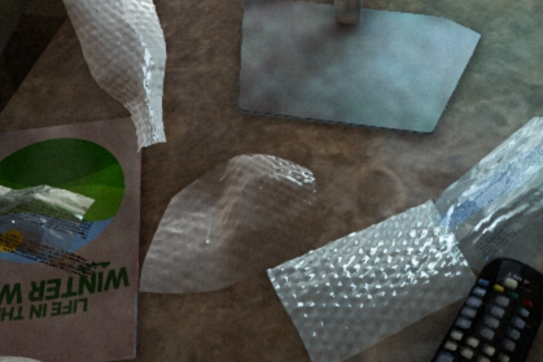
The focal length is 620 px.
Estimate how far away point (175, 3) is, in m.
0.660
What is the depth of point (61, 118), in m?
0.567
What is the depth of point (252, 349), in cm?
41.6
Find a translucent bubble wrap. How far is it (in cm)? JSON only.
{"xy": [123, 34], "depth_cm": 56.4}
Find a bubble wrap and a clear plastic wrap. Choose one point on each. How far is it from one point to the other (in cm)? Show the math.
Bubble wrap: at (277, 214), depth ≈ 43.1 cm
Clear plastic wrap: at (416, 266), depth ≈ 41.8 cm
Offset across the image ≈ 9.9 cm
Depth offset = 43.1 - 41.8 = 1.3 cm
Straight-line distance = sqrt(offset across the image^2 + depth offset^2) = sqrt(9.9^2 + 1.3^2) = 10.0 cm
